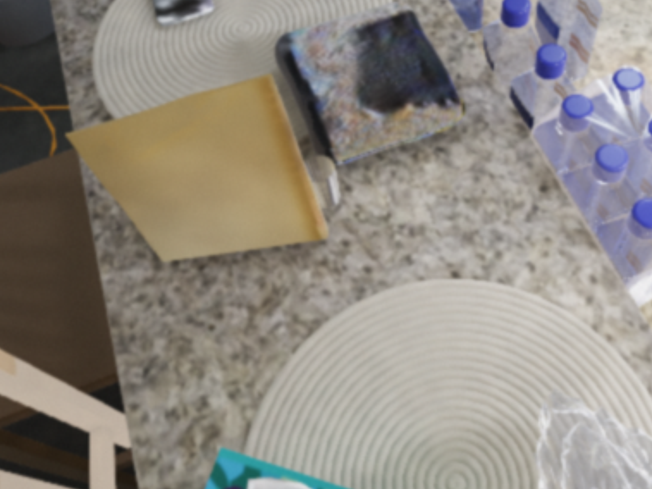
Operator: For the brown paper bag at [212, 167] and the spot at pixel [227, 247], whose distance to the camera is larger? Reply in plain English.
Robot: Between the brown paper bag at [212, 167] and the spot at pixel [227, 247], the more distant from the lens is the spot at pixel [227, 247].
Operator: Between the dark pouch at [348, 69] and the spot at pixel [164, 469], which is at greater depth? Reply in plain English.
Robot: Seen from the camera, of the dark pouch at [348, 69] and the spot at pixel [164, 469] the further one is the dark pouch at [348, 69].
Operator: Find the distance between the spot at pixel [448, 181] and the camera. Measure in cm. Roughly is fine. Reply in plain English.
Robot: The z-distance from the camera to the spot at pixel [448, 181] is 68cm.
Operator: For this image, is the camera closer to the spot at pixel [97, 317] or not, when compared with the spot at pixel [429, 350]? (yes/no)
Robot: No
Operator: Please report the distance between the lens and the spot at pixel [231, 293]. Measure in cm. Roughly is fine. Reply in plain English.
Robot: Relative to the camera, the spot at pixel [231, 293] sits at a depth of 67cm.
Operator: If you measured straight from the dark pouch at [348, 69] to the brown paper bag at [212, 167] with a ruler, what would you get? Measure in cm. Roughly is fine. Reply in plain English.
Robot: The vector from the dark pouch at [348, 69] to the brown paper bag at [212, 167] has a length of 20cm.
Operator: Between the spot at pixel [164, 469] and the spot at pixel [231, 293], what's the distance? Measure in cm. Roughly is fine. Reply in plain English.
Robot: The direct distance between the spot at pixel [164, 469] and the spot at pixel [231, 293] works out to 16cm.
